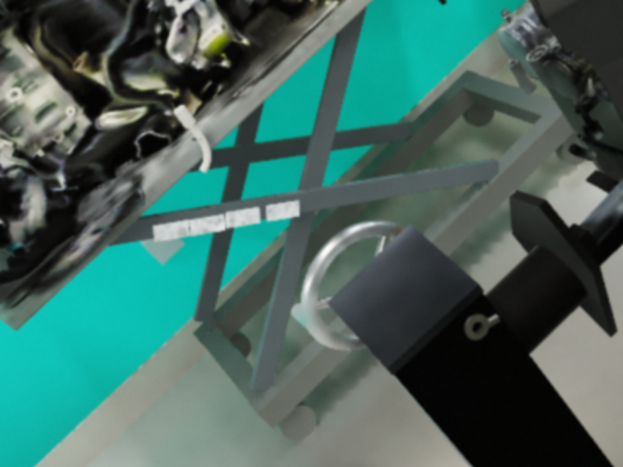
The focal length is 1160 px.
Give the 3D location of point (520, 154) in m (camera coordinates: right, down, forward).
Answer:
(0.501, -0.190, 2.760)

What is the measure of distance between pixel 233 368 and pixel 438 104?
0.933m

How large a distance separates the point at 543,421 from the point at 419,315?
8.69 inches

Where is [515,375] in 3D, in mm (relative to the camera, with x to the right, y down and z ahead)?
(243, 169, 1365)

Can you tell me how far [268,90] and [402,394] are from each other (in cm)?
76.3

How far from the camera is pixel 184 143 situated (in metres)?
2.403

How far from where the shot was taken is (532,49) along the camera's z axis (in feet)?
4.378

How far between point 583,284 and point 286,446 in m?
1.529

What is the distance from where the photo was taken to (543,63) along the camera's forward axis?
1281mm

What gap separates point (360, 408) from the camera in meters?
2.712

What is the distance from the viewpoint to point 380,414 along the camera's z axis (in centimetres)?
265.1

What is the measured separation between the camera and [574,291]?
138.1 centimetres

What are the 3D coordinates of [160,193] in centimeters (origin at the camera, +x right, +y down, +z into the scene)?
(-30.9, -8.2, 241.5)

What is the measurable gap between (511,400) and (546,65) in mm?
401

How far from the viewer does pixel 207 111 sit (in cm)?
243.5

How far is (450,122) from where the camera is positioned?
3.199 meters

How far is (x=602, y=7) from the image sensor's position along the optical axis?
97.0 cm
